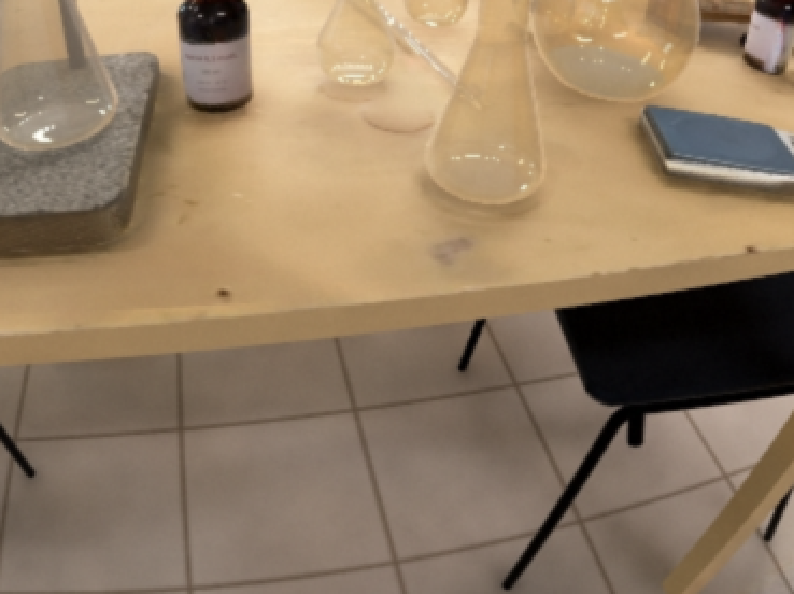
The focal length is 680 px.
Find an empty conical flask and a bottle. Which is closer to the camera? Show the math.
Empty conical flask: at (474, 117), depth ≈ 32.6 cm
Bottle: at (229, 72), depth ≈ 41.6 cm
Comparison: 32.6 < 41.6
Closer: empty conical flask
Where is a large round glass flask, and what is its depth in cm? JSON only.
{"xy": [618, 26], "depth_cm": 40.4}
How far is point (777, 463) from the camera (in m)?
0.65
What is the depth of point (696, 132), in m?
0.39
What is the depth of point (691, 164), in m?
0.36
